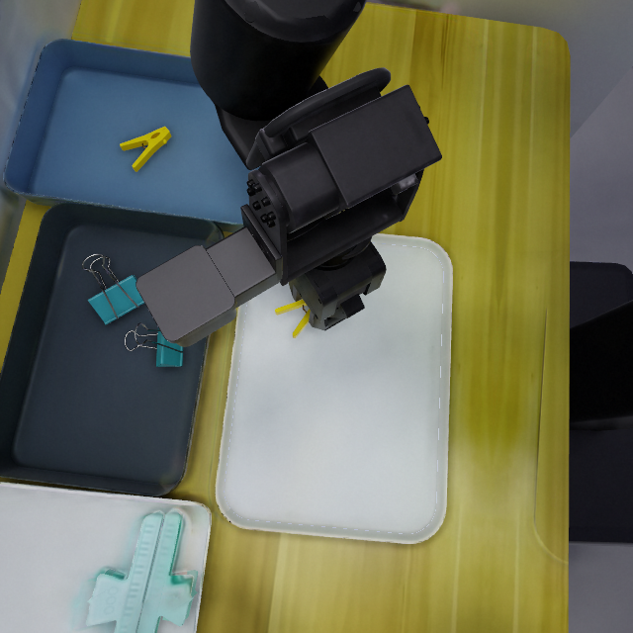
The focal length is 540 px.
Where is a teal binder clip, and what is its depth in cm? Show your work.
Location: (126, 299)
Opposite edges: (92, 254), (125, 313)
Apparent span = √((125 − 92)² + (313 − 254)²) = 68 px
Actual span ≈ 6.9 cm
Distance from the camera = focal length × actual span ÷ apparent span = 540 × 6.9 ÷ 68 = 54.8 cm
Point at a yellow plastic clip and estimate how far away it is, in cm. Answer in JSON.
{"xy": [155, 142], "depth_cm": 60.0}
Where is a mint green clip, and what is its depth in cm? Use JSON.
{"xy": [117, 601], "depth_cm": 48.1}
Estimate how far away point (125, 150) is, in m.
0.608
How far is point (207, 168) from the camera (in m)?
0.606
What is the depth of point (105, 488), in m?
0.484
